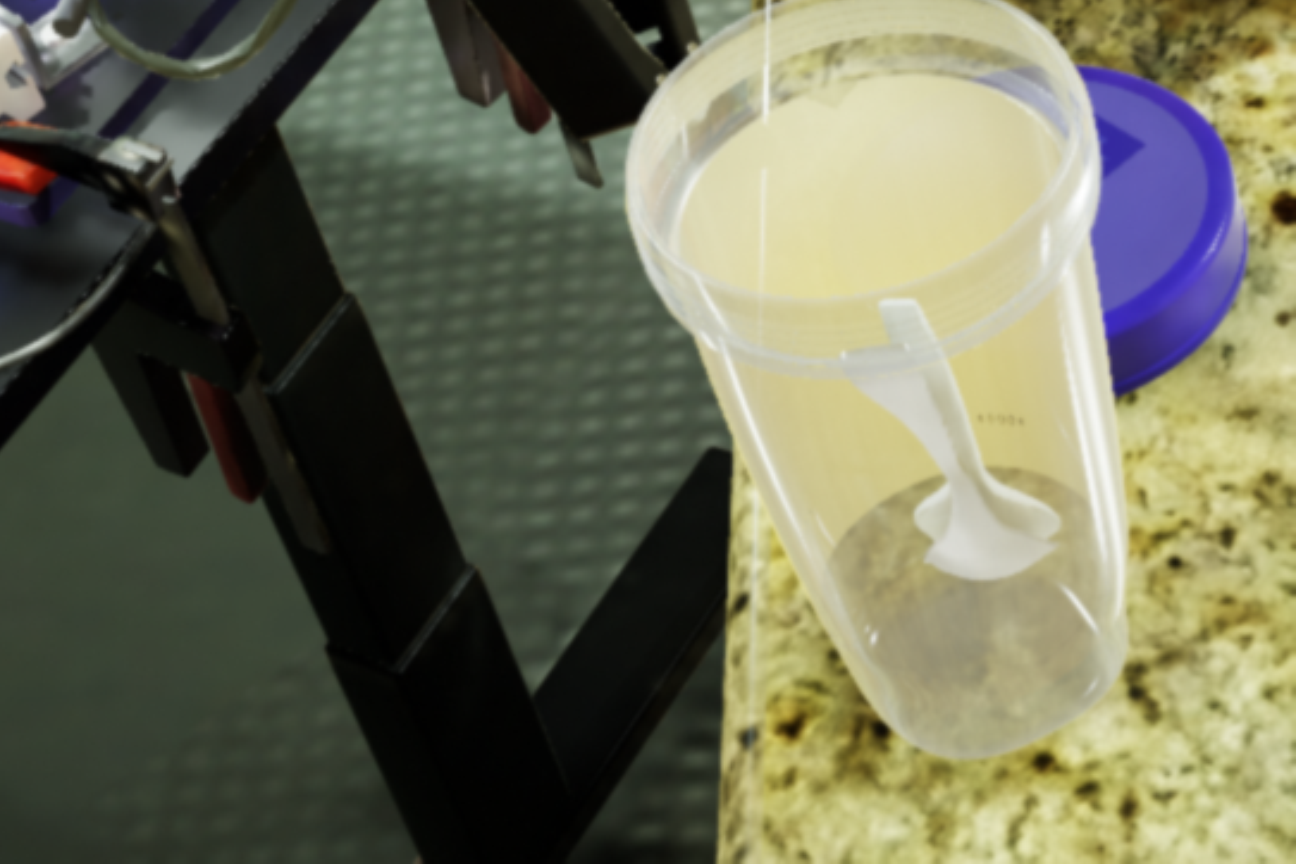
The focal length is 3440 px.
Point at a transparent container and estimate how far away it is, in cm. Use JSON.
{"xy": [965, 497], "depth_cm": 76.2}
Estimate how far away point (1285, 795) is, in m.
0.819
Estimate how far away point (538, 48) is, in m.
0.854
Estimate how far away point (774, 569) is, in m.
0.909
